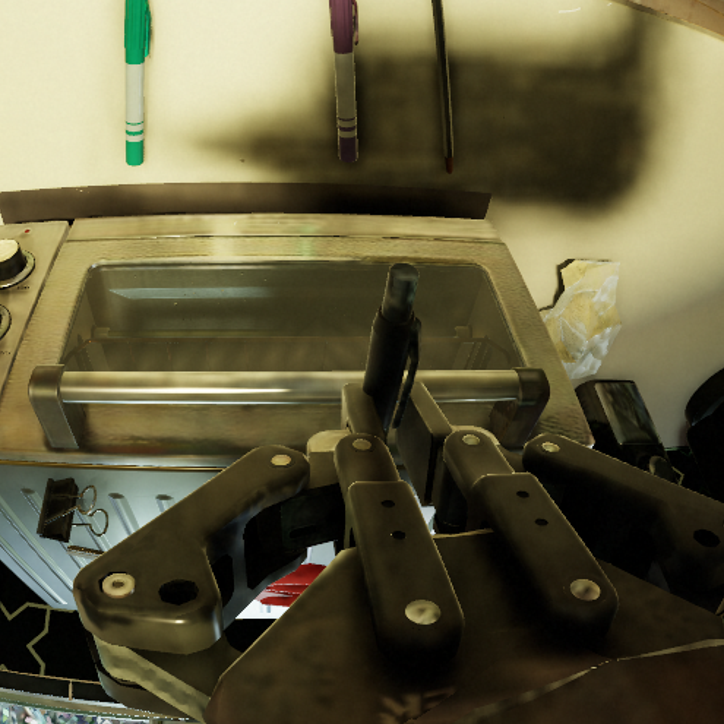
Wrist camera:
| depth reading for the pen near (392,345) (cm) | 14.1 |
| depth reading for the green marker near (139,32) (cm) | 31.5 |
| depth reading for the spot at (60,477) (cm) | 27.8 |
